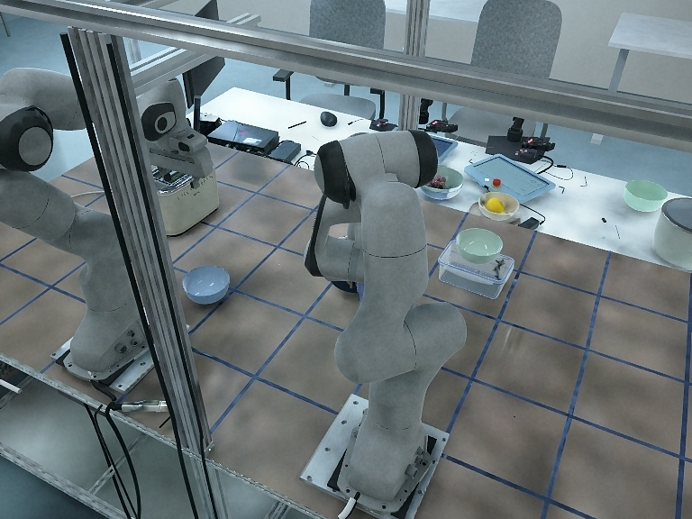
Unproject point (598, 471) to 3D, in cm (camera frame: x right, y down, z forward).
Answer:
(54.9, 46.1, 127.8)

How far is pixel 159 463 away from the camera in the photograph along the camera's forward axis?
207.4 centimetres

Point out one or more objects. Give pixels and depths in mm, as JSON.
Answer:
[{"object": "clear plastic container", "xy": [443, 273], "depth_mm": 1744}, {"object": "blue bowl", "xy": [204, 290], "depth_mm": 1717}, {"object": "power brick", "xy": [282, 152], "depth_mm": 2488}, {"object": "pale green bowl", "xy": [640, 199], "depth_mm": 2163}]

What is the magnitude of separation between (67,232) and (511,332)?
1.14 meters

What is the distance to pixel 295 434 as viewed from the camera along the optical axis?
1.34 metres

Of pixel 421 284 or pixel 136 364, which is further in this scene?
pixel 136 364

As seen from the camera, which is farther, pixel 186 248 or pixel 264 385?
pixel 186 248

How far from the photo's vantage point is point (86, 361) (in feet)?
4.66

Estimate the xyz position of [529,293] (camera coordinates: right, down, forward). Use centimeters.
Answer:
(54.0, 10.0, 173.2)

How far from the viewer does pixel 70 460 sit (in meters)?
2.08

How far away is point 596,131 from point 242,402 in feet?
3.62

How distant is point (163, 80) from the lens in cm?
84.0

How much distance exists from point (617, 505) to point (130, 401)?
1110mm

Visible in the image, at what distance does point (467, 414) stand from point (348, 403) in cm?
28.3

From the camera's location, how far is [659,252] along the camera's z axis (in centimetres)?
199.2

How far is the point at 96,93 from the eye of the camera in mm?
789

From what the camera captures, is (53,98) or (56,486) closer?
(53,98)

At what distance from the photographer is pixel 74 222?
50.66 inches
